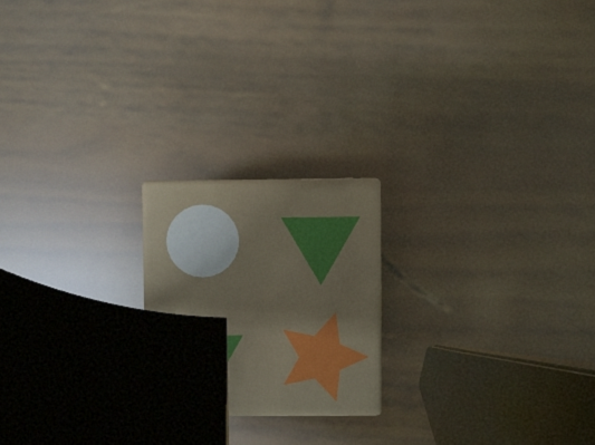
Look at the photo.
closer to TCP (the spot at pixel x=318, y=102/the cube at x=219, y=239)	cube at x=219, y=239
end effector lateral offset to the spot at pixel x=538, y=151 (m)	right 0.082
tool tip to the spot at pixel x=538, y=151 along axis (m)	0.066
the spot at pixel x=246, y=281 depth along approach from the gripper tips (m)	0.009
